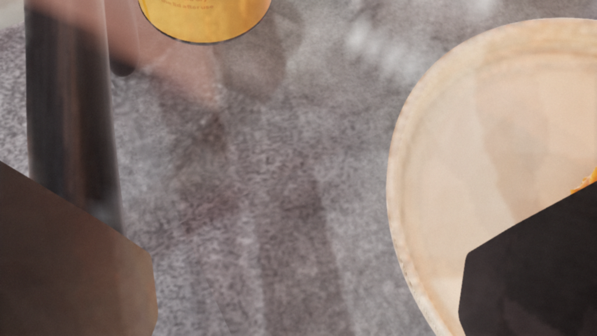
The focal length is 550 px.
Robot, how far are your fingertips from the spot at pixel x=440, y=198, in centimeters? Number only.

16.2

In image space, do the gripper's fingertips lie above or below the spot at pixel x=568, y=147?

below

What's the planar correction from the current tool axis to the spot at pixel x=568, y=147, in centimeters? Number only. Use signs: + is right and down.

12.1, 4.0

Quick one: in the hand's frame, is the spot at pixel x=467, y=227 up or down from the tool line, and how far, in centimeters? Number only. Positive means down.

6.5

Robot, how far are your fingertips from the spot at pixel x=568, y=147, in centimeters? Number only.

20.6

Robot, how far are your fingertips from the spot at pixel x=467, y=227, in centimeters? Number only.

16.2

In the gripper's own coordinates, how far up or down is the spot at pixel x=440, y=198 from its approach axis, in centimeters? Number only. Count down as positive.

5.5

